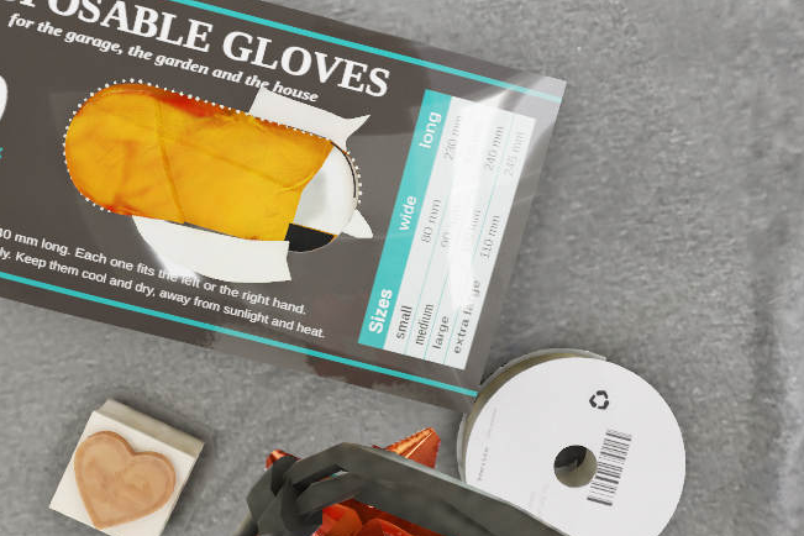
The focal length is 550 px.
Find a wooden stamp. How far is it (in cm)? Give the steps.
Position in the image: (111, 497)
Opposite edges: (75, 450), (177, 497)
Span in pixels = sqrt((177 - 75)^2 + (497 - 450)^2) = 112 px
True span: about 5.0 cm
Distance from the camera = focal length * true span / span in pixels = 550 * 5.0 / 112 = 24.6 cm
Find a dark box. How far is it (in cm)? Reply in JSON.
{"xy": [487, 140], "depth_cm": 20.2}
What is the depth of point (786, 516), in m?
0.273
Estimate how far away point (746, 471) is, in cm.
27.2
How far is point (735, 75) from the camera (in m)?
0.257
